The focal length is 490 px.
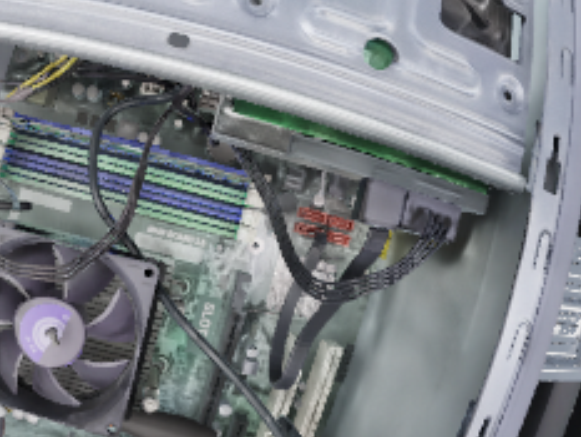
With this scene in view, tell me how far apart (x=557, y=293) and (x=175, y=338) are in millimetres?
196

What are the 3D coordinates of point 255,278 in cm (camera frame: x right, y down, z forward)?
(-1.9, 3.4, 27.1)

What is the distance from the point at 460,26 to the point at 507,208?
73 mm

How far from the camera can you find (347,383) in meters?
0.279

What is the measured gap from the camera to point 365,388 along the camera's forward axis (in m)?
0.257

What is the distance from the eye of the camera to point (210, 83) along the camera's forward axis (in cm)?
13.1

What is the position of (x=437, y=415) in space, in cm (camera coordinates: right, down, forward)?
(6.5, 8.1, 18.9)

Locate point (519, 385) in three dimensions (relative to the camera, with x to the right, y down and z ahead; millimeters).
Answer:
(80, 55, 148)

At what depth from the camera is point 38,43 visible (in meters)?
0.118

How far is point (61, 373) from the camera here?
8.18 inches

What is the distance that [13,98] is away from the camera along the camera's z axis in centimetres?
18.7

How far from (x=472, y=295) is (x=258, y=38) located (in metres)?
0.133

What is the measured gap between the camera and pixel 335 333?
285 millimetres

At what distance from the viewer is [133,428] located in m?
0.240

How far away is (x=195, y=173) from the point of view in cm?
25.7
